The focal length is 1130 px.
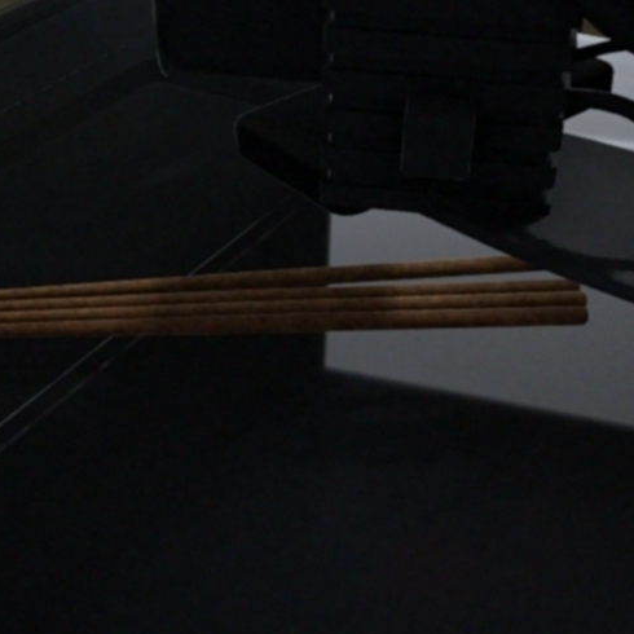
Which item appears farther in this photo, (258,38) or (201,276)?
(201,276)

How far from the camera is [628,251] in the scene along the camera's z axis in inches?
7.76

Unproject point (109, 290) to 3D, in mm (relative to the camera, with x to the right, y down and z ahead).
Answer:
(-78, -10, 425)

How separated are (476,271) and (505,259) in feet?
0.038

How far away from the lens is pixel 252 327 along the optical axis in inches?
15.87

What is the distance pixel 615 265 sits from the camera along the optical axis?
0.194 metres

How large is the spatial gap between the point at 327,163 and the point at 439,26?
0.033 metres

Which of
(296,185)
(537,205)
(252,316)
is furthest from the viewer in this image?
(296,185)

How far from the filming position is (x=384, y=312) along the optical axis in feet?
1.321

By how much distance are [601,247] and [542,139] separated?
22 mm

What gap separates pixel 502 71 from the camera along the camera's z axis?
0.624 ft

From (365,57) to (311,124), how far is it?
0.312 metres

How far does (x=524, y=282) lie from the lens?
1.357 feet

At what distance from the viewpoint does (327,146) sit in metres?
0.204

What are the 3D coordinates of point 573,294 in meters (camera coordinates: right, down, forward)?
(0.092, -0.008, 0.406)

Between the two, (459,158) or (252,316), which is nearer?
(459,158)

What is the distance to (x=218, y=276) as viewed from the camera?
1.399 ft
